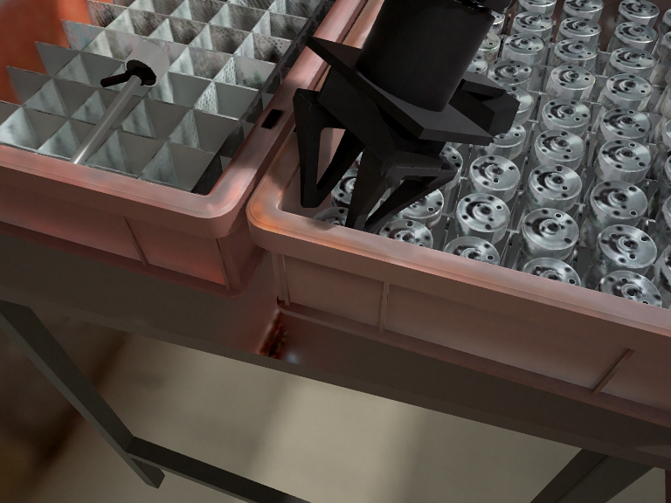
Question: Distance of the spot at pixel x=528, y=141 relative to the spot at pixel x=228, y=204 (inches)? Leave out the unit.
Answer: 10.9

Question: Distance of the spot at pixel x=614, y=290 relative to the spot at pixel x=333, y=131 (inches)? Leave out the unit.
Answer: 8.6

Question: Distance of the spot at pixel x=485, y=127 relative to the spot at pixel x=390, y=71 (inches)? Leave out the unit.
Answer: 4.2

